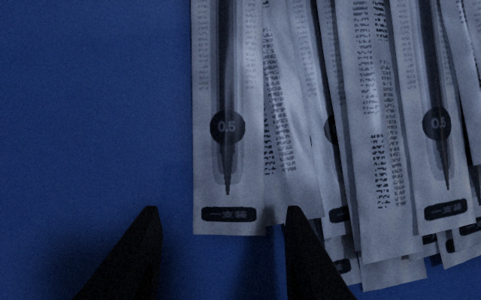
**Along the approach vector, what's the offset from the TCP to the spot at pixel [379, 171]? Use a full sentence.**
The along-axis distance from the fingertips to the spot at pixel [379, 171] works out to 20 millimetres.

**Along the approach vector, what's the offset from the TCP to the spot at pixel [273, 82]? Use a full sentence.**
The along-axis distance from the fingertips to the spot at pixel [273, 82] works out to 43 millimetres.

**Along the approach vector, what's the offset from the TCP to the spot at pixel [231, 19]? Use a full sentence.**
The along-axis distance from the fingertips to the spot at pixel [231, 19] works out to 56 millimetres.

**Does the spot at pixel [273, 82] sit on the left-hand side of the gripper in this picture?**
no

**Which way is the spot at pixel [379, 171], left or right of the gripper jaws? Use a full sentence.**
With respect to the fingers, the spot at pixel [379, 171] is located on the right.

